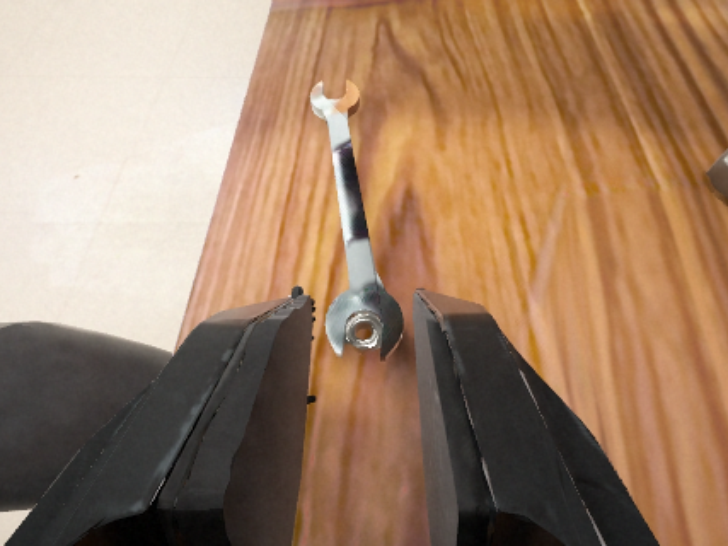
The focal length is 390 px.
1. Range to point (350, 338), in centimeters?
9.1 cm.
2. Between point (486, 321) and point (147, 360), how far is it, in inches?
10.0 in.
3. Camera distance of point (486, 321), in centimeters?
4.7 cm.
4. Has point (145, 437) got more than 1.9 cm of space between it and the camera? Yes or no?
Yes.
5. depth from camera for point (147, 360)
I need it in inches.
9.7 in.
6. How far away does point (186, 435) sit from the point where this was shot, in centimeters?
3.3 cm.
